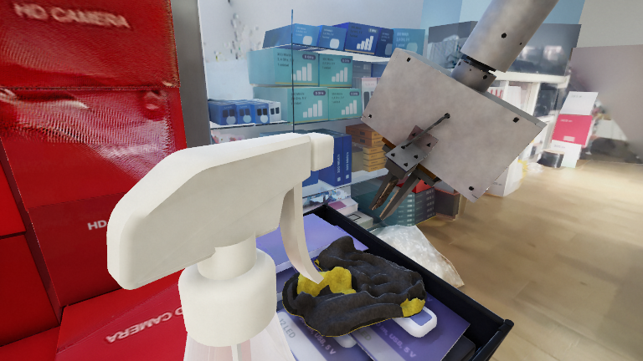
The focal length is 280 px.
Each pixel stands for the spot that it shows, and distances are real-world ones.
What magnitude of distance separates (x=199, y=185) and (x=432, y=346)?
16.03 inches

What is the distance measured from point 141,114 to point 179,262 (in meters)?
0.196

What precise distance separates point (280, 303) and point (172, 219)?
0.431 m

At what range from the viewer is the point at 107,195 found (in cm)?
22.2

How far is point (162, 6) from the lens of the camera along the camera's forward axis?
20.9 centimetres

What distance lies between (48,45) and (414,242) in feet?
5.535

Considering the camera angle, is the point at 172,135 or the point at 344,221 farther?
the point at 344,221

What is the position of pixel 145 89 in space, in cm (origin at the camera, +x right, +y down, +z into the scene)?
(-13.5, -7.0, 21.8)

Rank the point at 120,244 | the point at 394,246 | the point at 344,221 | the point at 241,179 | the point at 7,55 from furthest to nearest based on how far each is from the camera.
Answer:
the point at 394,246
the point at 344,221
the point at 7,55
the point at 241,179
the point at 120,244

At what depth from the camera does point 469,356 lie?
38.3cm

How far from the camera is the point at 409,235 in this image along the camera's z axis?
1.715 meters

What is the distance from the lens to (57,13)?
0.588 ft

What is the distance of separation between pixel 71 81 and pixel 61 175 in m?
0.066

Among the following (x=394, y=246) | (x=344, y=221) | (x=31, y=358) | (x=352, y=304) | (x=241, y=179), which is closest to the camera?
(x=241, y=179)

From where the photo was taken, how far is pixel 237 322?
0.269ft

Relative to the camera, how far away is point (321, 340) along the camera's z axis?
0.389 metres

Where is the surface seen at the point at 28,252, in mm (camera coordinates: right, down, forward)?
(-213, 53, 207)

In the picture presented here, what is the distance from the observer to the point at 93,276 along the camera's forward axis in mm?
232

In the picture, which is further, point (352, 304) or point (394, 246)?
point (394, 246)

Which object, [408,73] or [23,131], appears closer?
[23,131]

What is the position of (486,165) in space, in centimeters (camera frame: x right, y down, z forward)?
(14.6, -1.4, 25.2)

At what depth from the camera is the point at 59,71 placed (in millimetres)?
187
